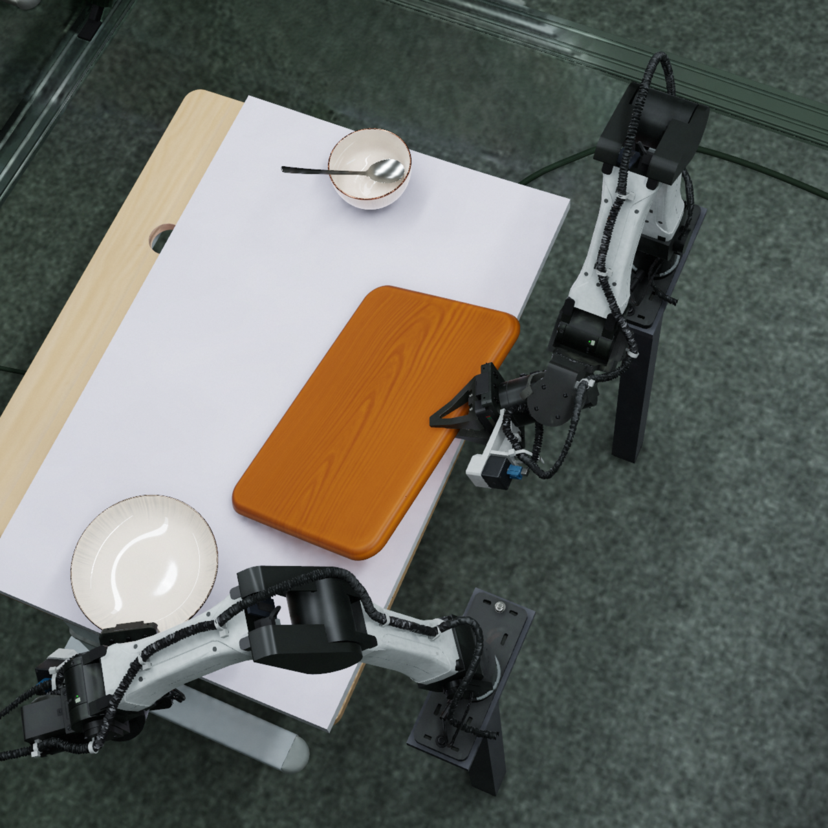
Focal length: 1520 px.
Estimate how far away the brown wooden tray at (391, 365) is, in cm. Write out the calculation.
Actual span ~ 37.3 cm
Opposite edges: (296, 537), (450, 298)
Apparent span = sqrt((450 - 296)**2 + (537 - 298)**2) = 284 px
Distance = focal length * actual span / apparent span = 1520 * 37.3 / 284 = 199.6 cm
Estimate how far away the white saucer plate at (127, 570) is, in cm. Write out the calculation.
Actual span ~ 17.8 cm
Opposite edges: (71, 560), (217, 565)
Apparent span = sqrt((217 - 71)**2 + (565 - 560)**2) = 146 px
Distance = focal length * actual span / apparent span = 1520 * 17.8 / 146 = 185.3 cm
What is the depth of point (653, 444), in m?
2.649
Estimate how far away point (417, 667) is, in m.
1.650
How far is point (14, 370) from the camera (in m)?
2.797
